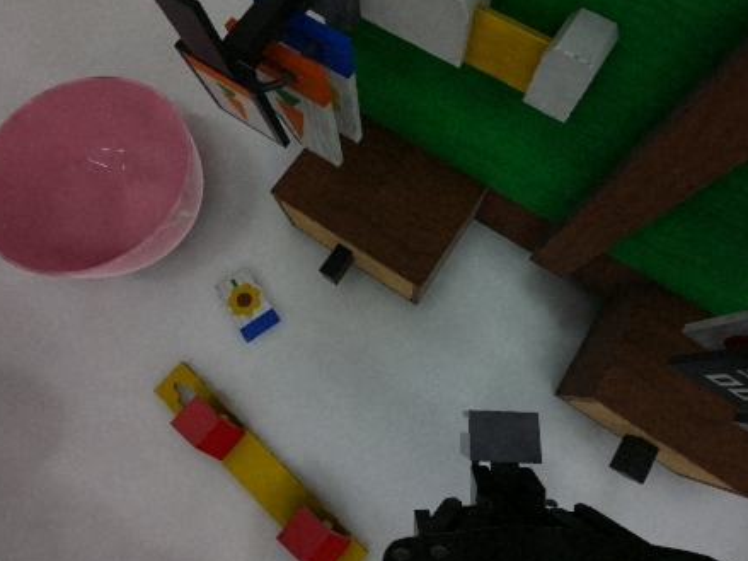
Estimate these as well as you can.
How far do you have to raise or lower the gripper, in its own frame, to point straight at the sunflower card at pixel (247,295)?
7.4 cm up
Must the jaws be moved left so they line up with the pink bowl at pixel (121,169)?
yep
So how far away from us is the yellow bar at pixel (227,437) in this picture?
about 29.6 cm
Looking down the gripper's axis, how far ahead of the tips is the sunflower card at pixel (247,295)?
about 14.6 cm
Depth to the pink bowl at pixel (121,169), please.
about 36.0 cm
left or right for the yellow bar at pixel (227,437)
left
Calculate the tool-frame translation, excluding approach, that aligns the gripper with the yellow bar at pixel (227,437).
16.3 cm left and 2.3 cm down
